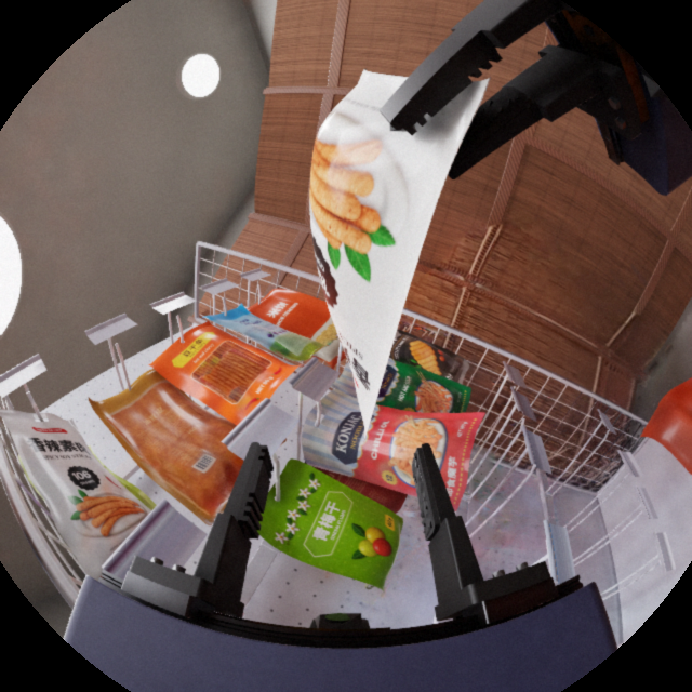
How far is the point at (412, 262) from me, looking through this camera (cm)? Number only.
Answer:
9
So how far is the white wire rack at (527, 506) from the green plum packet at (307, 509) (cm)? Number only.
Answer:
65
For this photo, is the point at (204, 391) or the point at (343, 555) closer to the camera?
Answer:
point at (343, 555)
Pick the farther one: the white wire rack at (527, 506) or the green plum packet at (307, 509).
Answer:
white wire rack
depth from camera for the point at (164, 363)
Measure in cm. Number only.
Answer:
41
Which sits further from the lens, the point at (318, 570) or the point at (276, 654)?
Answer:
point at (318, 570)
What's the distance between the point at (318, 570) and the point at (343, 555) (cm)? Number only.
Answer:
20
